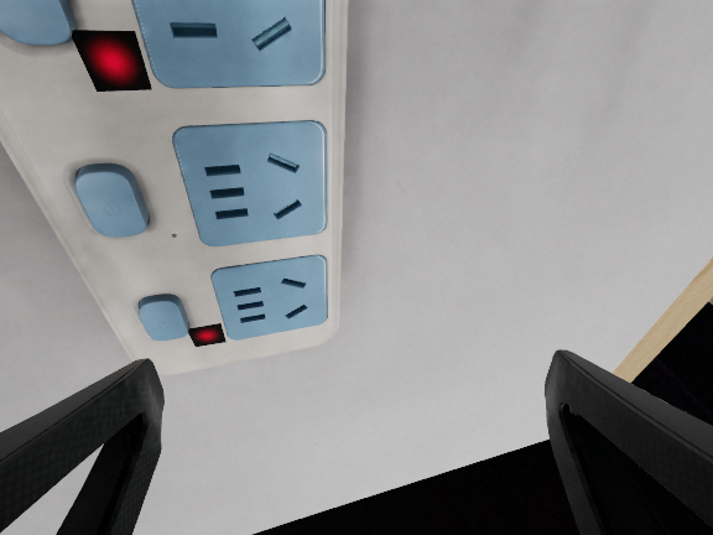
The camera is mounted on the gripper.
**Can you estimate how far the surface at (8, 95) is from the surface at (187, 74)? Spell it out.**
three centimetres

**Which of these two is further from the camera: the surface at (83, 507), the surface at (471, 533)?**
the surface at (471, 533)

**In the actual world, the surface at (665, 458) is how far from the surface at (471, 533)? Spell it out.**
one hundred eighteen centimetres

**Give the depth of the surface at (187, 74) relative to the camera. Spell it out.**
eight centimetres

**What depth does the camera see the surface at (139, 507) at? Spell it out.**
nine centimetres

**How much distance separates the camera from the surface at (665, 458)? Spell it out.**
six centimetres

